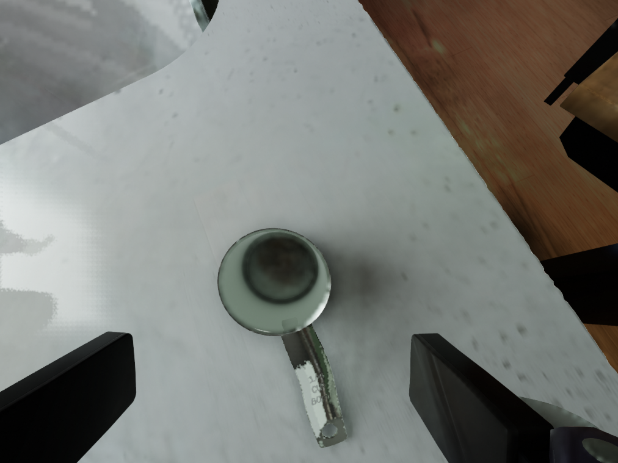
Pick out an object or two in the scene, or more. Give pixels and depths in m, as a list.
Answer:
- small silver measuring cup (287,266): 0.158 m

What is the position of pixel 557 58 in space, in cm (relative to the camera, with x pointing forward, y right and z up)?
(124.0, 111.9, 77.2)

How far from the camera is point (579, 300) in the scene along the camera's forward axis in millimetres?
535

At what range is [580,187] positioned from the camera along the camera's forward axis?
1.04m

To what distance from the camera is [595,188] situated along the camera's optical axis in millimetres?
1035

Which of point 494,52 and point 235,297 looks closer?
point 235,297

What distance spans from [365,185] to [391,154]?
0.03m

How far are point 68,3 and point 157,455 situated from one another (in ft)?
2.00

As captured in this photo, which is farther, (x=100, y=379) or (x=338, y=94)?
(x=338, y=94)

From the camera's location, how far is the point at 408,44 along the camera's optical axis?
1.38 meters

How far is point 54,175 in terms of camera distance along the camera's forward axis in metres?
0.22

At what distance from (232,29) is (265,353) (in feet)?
0.90

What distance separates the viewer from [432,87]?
1.28 metres

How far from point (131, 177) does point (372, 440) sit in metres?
0.25

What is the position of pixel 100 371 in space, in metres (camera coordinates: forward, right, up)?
(0.061, -0.052, -0.035)

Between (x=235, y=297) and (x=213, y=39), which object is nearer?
(x=235, y=297)

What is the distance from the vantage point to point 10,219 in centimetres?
21.3

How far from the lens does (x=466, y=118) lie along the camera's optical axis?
120.7cm
